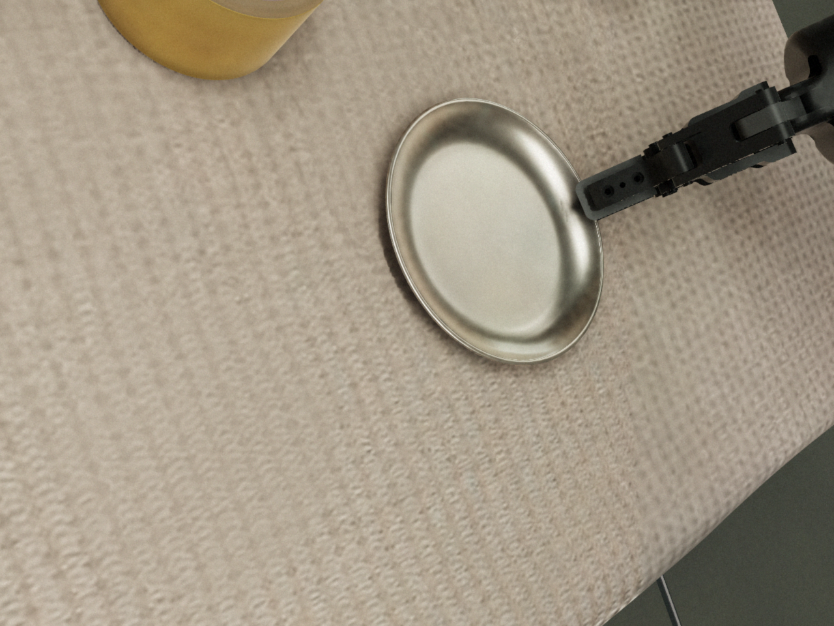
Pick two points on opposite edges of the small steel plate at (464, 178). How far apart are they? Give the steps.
True span ≈ 13.9 cm
Opposite edges: (441, 101), (546, 361)
Apparent span = √((546 - 441)² + (361 - 101)²) = 280 px
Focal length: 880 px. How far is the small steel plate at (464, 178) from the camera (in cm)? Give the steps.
Distance = focal length × true span / apparent span = 880 × 13.9 / 280 = 43.7 cm
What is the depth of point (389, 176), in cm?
40.4
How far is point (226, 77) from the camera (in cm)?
38.0
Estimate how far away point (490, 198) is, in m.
0.46
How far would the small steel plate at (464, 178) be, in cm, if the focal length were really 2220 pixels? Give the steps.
Distance = focal length × true span / apparent span = 2220 × 13.9 / 280 = 110.2 cm
